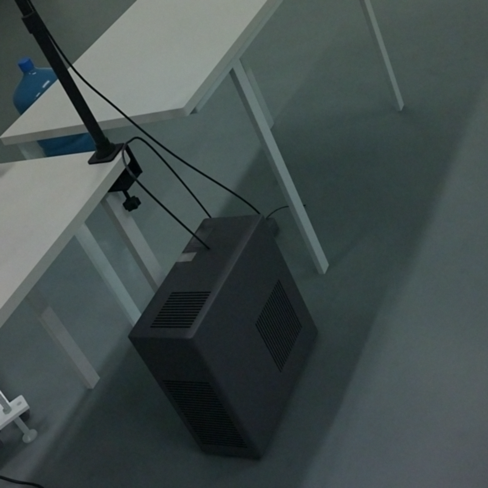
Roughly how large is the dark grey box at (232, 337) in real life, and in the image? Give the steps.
Physical size ≈ 46.7 cm
Opposite edges: (180, 418), (284, 258)
Size in the image = √((284 - 180)² + (418 - 258)²) = 191 px
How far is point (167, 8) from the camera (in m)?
2.530
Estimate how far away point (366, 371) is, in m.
2.098
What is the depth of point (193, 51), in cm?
215.0
